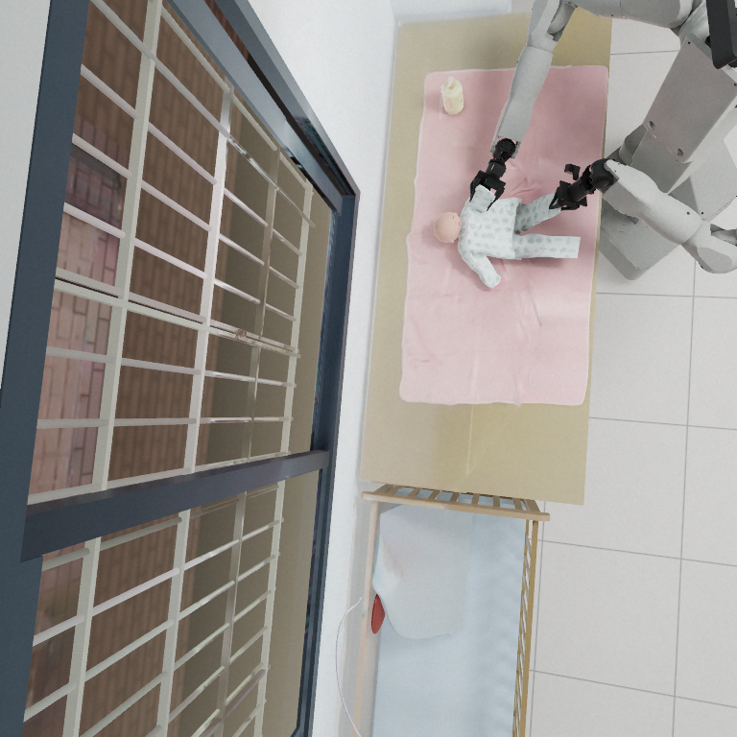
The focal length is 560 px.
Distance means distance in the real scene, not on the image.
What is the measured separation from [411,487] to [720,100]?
70.43 inches

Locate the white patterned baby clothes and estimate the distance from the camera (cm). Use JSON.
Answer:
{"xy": [502, 215], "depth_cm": 200.5}

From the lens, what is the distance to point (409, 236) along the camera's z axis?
214.3 cm

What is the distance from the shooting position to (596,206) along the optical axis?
2.002 metres

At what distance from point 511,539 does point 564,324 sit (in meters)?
0.912

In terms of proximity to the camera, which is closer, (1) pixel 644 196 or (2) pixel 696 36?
(2) pixel 696 36

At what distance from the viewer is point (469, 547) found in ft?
7.389

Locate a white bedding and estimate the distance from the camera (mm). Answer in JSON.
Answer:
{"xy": [416, 558], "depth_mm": 2196}

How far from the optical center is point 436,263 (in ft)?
6.927

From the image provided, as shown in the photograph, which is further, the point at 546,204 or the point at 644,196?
the point at 546,204

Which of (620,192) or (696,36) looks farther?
(620,192)

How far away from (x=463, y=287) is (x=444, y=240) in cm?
18.6

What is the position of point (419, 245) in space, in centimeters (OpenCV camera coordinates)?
(19.6, -47.0, 213.1)

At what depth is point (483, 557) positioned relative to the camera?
2.305 m

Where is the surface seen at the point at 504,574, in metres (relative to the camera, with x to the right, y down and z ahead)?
(0.554, 0.839, 2.282)

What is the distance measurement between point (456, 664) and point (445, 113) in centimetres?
219.9

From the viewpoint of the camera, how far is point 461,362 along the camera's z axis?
206.1cm

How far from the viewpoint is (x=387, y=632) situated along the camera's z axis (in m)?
2.364

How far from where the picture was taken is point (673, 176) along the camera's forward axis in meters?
1.908
